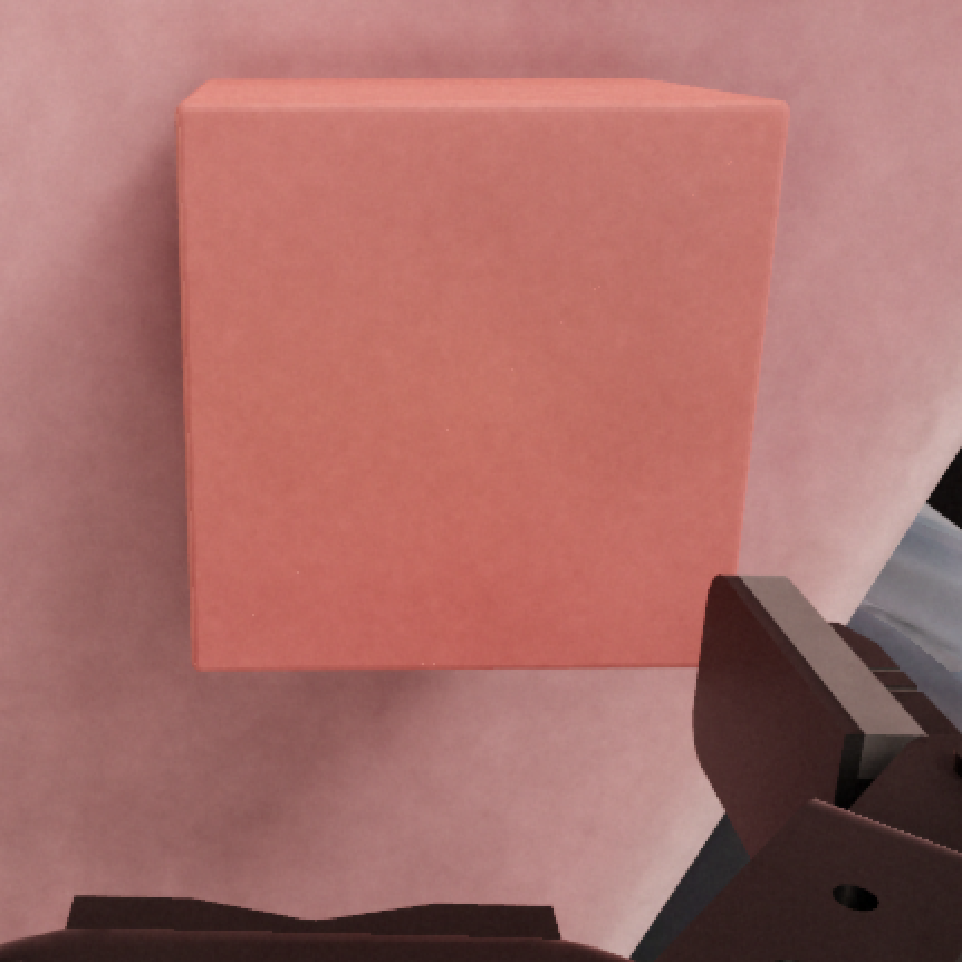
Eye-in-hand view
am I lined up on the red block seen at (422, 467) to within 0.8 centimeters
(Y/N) N
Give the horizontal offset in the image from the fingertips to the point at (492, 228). right 2.2 centimeters
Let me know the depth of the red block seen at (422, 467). approximately 16.9 centimeters
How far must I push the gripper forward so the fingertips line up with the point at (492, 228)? approximately 2.2 centimeters
